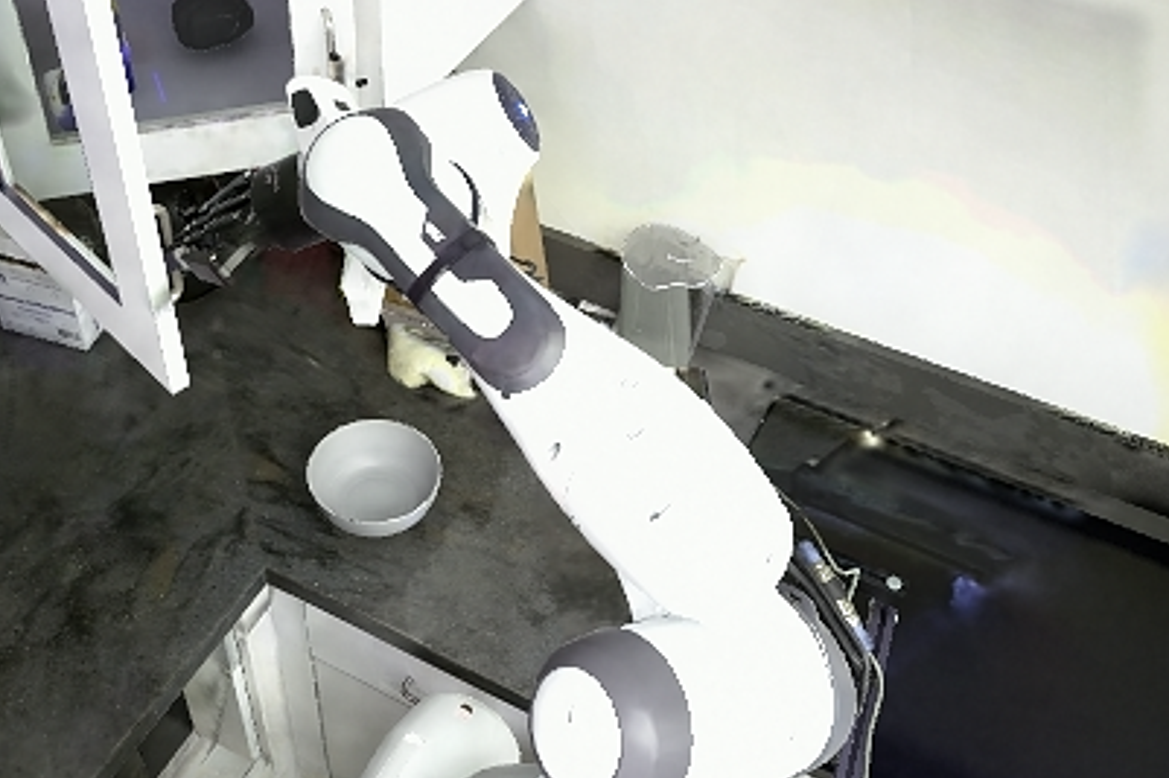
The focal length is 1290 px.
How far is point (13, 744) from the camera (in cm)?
145.6
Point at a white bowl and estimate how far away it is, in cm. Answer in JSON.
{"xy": [368, 461], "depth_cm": 170.9}
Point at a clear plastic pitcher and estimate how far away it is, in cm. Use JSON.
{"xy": [660, 243], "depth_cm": 173.5}
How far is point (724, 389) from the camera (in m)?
1.804
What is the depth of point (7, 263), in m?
1.787
